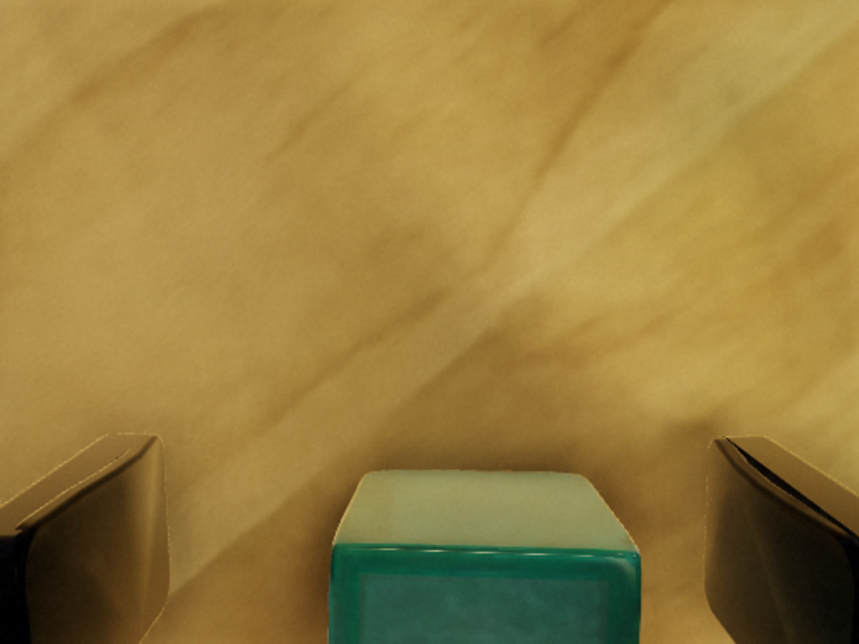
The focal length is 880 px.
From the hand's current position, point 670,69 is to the right.
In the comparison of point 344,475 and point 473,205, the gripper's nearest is point 344,475.
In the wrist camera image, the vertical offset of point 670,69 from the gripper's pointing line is 2.2in up.
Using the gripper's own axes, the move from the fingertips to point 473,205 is 0.2in right, 1.5in up and 0.5in forward.
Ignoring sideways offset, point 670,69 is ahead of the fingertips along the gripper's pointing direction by 0.5in.
